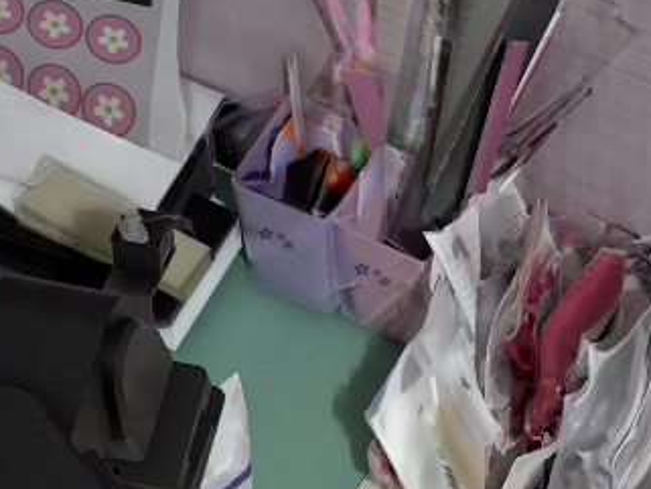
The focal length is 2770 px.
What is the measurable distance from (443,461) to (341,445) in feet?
0.413

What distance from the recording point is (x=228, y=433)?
1432 mm

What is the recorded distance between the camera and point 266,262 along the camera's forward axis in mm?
1667

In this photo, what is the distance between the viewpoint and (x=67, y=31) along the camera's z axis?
1686 mm

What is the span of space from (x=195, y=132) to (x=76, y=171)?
77 millimetres

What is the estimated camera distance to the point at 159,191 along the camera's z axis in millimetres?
1662

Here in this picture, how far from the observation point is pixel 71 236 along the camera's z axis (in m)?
1.639

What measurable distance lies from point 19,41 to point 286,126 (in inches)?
7.29

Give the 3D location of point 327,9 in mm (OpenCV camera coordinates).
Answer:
(1, -135, 1589)

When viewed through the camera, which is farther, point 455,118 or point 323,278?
point 323,278

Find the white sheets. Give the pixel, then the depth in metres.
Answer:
(45, 138), 1.693 metres

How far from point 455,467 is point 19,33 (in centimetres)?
42.2

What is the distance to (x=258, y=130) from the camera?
171.7cm

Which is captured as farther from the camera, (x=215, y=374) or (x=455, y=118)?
(x=215, y=374)

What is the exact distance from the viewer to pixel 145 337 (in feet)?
4.197

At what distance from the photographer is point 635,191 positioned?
1.553 meters

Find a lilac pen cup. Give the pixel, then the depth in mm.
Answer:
[280, 254], 1651 mm

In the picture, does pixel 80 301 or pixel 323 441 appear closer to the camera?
pixel 80 301

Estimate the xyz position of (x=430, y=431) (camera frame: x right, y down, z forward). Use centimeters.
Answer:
(5.7, 10.1, 150.0)
